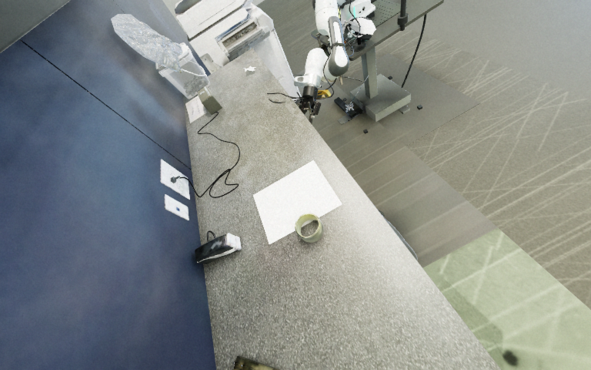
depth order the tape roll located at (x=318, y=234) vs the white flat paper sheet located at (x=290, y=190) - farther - the white flat paper sheet
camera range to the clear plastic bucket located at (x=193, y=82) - 145.6 centimeters
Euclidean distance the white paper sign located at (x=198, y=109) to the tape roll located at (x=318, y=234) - 120.0 centimeters
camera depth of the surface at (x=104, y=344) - 40.4 centimeters
